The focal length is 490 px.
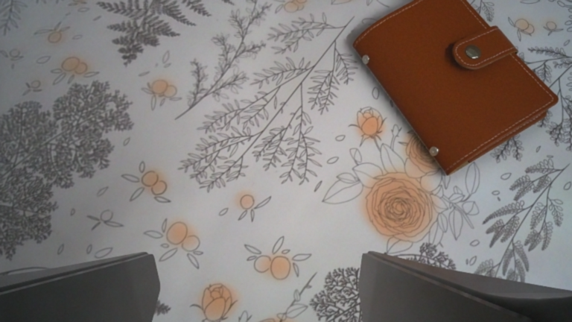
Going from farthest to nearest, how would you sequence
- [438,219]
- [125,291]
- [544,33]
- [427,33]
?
[544,33], [427,33], [438,219], [125,291]

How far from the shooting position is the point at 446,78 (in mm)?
296

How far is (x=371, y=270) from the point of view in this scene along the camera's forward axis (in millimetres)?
99

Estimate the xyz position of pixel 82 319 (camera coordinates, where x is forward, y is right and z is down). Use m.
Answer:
(0.074, -0.031, 0.024)

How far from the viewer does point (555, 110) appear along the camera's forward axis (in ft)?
1.03

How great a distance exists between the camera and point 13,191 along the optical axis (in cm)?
28.4

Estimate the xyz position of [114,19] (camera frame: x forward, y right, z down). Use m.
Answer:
(0.329, -0.114, -0.095)

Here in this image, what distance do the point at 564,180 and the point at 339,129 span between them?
5.45 inches

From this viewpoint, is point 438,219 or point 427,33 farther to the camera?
point 427,33

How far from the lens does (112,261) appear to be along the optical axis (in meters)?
0.09

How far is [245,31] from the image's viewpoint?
0.33 meters

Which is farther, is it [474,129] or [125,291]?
[474,129]

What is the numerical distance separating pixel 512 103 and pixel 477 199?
0.194ft

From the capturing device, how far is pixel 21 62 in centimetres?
31.5

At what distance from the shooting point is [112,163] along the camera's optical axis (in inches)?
11.49

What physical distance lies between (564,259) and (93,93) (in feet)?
0.97

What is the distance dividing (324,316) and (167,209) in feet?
0.35
